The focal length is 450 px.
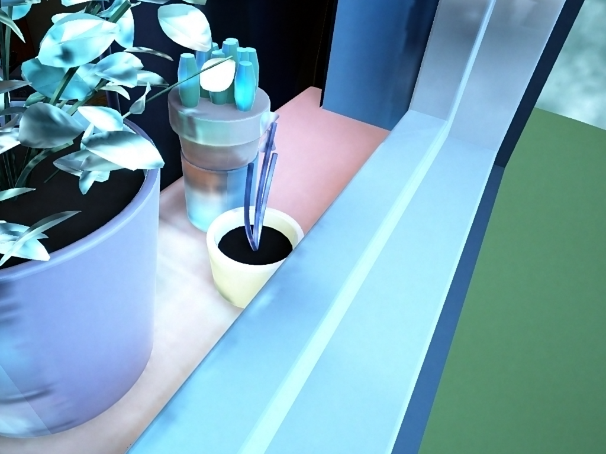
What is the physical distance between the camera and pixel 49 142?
0.09 meters

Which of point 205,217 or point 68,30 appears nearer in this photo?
point 68,30

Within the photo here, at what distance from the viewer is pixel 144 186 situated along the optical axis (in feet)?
0.43

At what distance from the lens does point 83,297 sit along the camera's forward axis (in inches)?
4.80

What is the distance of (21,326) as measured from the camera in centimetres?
11.5

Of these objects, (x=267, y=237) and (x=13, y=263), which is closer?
(x=13, y=263)

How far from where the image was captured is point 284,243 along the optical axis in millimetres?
223

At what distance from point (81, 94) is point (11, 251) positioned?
0.188 feet

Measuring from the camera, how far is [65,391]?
14.5 cm

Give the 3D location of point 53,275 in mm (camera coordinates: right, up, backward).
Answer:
(-61, -12, -109)

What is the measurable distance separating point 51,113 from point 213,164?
12.6 centimetres

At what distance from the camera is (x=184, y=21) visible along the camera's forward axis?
0.12m

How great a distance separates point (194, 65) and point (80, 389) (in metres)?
0.14

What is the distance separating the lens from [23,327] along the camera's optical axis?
11.6cm

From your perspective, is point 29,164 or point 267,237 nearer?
point 29,164

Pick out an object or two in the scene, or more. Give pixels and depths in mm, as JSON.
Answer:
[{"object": "seedling", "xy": [243, 234], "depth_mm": 225}, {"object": "large potted plant", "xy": [59, 174], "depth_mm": 147}]

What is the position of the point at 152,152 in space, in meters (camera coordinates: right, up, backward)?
(-0.035, 0.018, -0.105)
